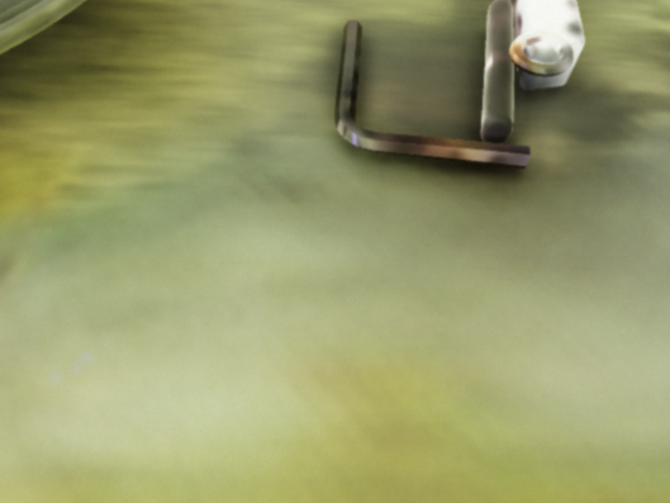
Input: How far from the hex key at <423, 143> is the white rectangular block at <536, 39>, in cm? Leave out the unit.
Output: 6
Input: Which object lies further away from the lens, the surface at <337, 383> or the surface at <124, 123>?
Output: surface at <124, 123>
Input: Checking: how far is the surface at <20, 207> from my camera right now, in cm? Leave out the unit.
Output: 15
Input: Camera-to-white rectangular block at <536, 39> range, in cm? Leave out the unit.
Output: 15
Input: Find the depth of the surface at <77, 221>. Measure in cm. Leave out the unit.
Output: 15
